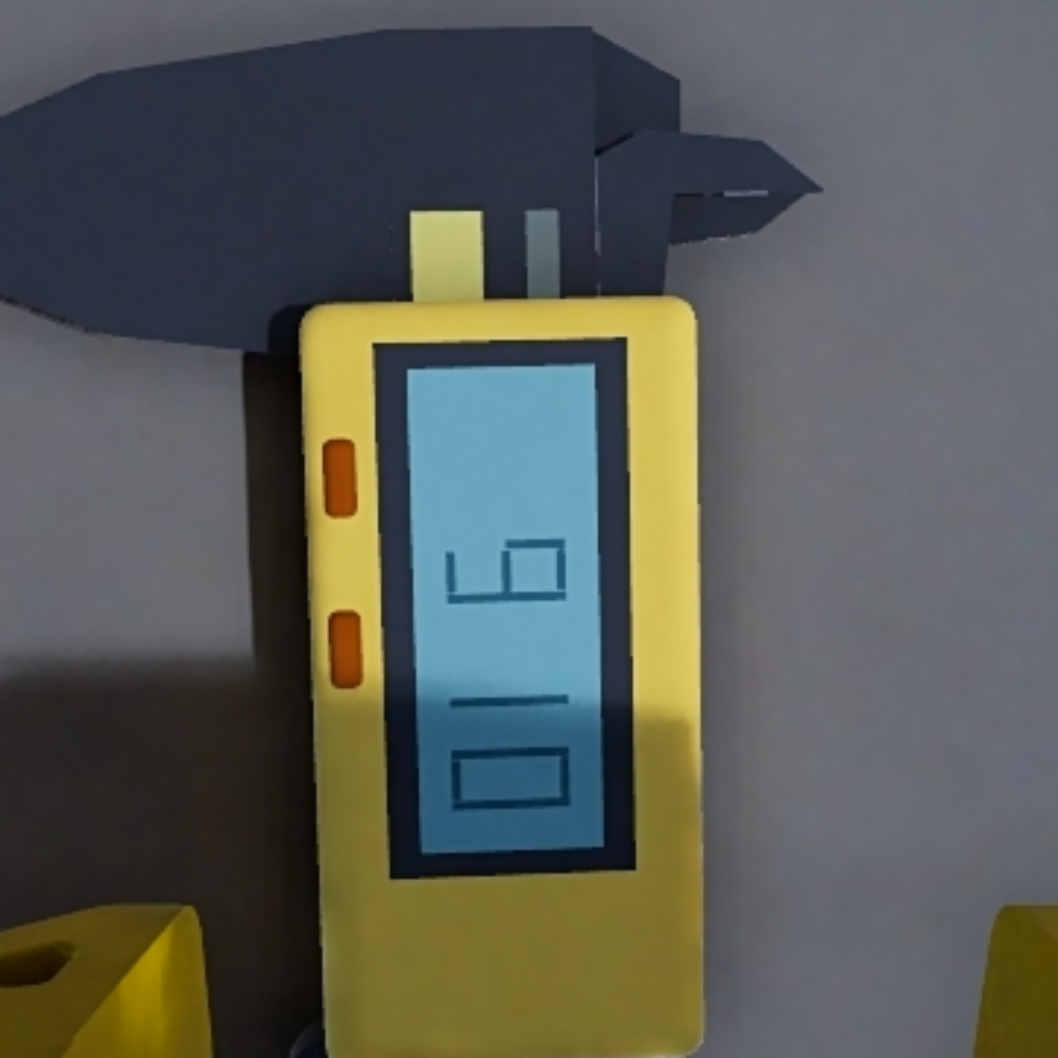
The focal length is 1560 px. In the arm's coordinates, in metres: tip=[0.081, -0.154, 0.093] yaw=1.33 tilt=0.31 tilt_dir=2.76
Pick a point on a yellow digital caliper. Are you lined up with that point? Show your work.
Yellow digital caliper: at (446, 608)
Spot straight below the gripper: (555, 828)
Error right in the picture: about -0.008 m
Error up in the picture: about 0.017 m
Picture right, in the arm's axes = (cos(yaw), sin(yaw)) = (cos(1.33), sin(1.33)) = (0.238, 0.971)
Picture up, in the arm's axes = (-sin(yaw), cos(yaw)) = (-0.971, 0.238)
Move = error right * picture right + error up * picture up = -0.008 * (0.238, 0.971) + 0.017 * (-0.971, 0.238) = (-0.018, -0.004) m
Target = tip + move = (0.081, -0.154) + (-0.018, -0.004) = (0.063, -0.158) m
Distance to move = sqrt((-0.018)^2 + (-0.004)^2) = 0.018 m
Lined up (within 0.02 m)? 0.018 < 0.02, so yes
